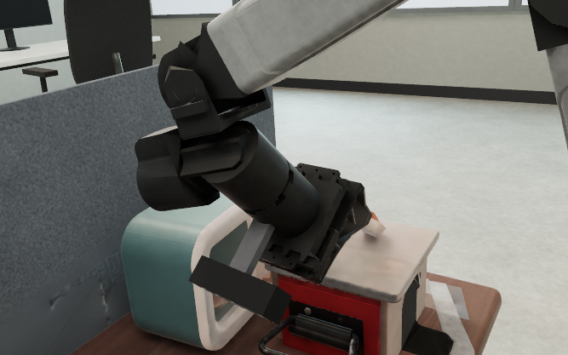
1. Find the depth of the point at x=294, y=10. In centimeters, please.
32.6 cm
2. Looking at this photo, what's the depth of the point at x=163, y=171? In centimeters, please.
42.3 cm
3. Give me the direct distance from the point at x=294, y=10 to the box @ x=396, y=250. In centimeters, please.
31.8 cm
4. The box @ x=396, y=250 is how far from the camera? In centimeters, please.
55.7 cm
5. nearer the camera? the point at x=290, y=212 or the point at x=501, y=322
The point at x=290, y=212
